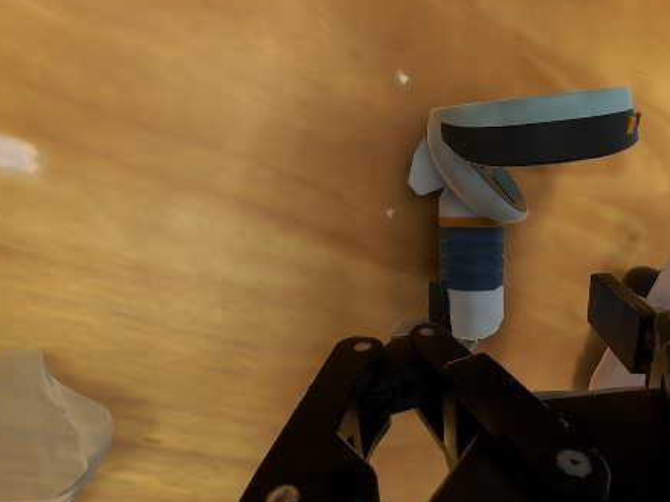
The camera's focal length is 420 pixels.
[request] Please tell me the depth of the hand controller located at (449, 159) as seen from the camera. I need it in centimeters. Format: JSON
[reply] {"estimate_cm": 17.3}
[request] Please tell me the depth of the spot at (130, 162) as seen from the camera. I need it in centimeters. Format: JSON
[reply] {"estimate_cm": 21.1}
[request] Please tell me the depth of the spot at (157, 189) as seen from the camera. I need it in centimeters. Format: JSON
[reply] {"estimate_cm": 21.2}
[request] Please tell me the depth of the spot at (542, 426) as seen from the camera. I need it in centimeters. Format: JSON
[reply] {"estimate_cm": 6.9}
[request] Please tell me the depth of the spot at (415, 366) as seen from the camera. I need it in centimeters. Format: JSON
[reply] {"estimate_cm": 11.2}
[request] Please tell me the depth of the spot at (93, 52) as seen from the camera. I need it in centimeters. Format: JSON
[reply] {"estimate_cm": 20.8}
[request] Check whether the distance from the camera to the spot at (37, 305) exceeds 10 centimeters. Format: JSON
[reply] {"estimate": true}
